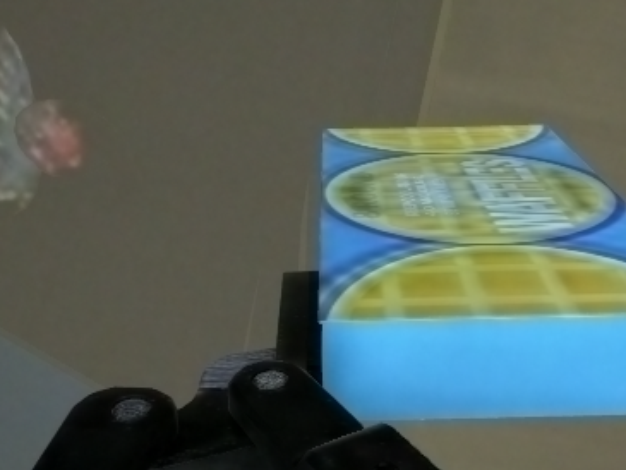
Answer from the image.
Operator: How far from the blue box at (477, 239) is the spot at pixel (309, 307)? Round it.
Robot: 0.04 m
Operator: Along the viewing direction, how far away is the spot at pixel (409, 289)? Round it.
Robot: 0.15 m
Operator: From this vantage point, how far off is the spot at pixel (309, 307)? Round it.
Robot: 0.14 m
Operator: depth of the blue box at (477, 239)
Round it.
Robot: 0.17 m
